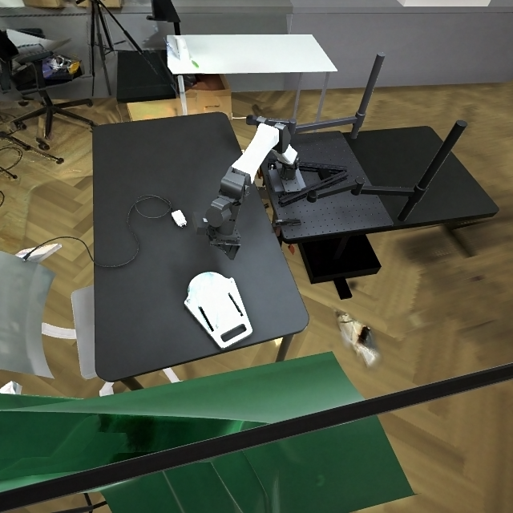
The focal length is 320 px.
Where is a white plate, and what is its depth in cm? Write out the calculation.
Location: (216, 296)
Opposite edges: (197, 320), (240, 296)
Apparent span = sqrt((240 - 197)^2 + (320 - 296)^2) = 49 px
True span: about 16.3 cm
Depth = focal length * true span / apparent span = 320 * 16.3 / 49 = 106.4 cm
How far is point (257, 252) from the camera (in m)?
1.246
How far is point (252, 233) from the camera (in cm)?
129.6
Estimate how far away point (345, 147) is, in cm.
161.7
